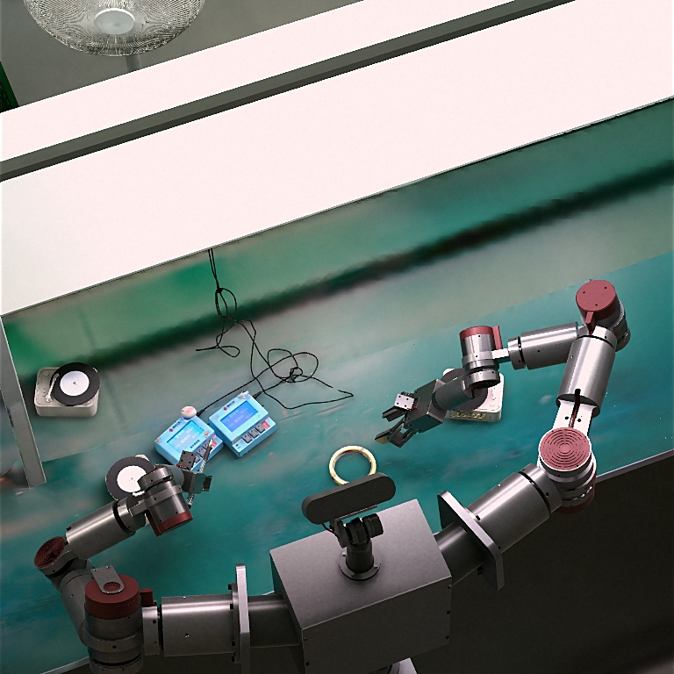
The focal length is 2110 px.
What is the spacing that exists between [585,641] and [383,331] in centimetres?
92.6

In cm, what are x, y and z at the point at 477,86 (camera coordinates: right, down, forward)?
(27.7, -49.2, 413.8)

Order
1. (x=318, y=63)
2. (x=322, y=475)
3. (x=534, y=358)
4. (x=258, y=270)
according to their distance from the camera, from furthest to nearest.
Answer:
1. (x=258, y=270)
2. (x=322, y=475)
3. (x=534, y=358)
4. (x=318, y=63)

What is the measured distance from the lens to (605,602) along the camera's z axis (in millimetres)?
4915

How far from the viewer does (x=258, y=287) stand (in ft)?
15.037

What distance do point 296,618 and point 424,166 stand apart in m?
0.962

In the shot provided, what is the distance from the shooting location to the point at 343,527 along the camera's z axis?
137.04 inches

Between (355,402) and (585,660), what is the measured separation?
3.009ft

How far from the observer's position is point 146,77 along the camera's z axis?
4.174 m

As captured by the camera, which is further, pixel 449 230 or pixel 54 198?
pixel 449 230

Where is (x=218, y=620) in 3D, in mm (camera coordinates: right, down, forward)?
(-203, 484, 3604)

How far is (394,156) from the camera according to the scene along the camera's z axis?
405.0 cm

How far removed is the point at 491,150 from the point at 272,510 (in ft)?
2.808

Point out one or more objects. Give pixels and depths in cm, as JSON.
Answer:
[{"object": "blue tester", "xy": [247, 427], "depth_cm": 431.9}, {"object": "yellow tape roll", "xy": [353, 448], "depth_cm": 432.7}, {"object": "grey metal post", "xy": [31, 456], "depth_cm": 422.0}, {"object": "white record player", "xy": [54, 388], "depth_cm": 440.0}]

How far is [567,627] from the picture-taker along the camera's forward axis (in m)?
4.884

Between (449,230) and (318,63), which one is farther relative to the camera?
(449,230)

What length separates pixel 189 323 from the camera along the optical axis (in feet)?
14.888

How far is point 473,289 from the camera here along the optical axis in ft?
14.976
